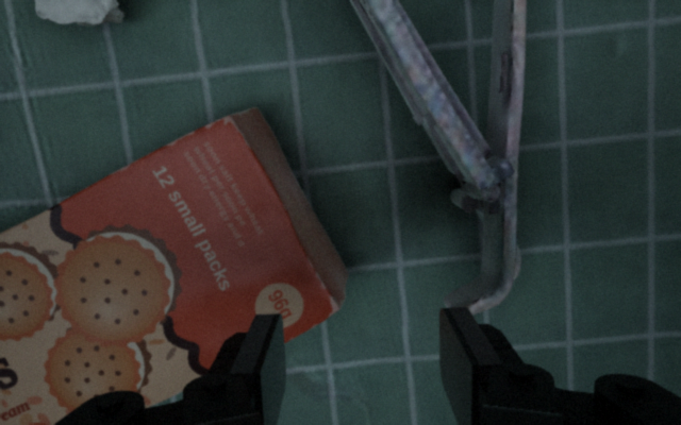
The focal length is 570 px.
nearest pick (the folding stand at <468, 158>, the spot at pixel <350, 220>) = folding stand at <468, 158>
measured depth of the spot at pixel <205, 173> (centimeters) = 20.5
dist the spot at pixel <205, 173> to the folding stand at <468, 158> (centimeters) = 9.3
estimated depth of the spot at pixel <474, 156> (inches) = 7.6
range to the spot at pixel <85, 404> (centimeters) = 10.7
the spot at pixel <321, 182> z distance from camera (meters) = 0.256
